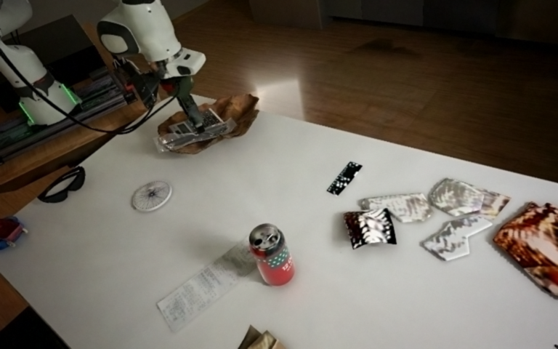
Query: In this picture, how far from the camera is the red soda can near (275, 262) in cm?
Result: 66.0
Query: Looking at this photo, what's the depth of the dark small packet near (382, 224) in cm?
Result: 74.3
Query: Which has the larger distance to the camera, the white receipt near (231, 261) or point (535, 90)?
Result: point (535, 90)
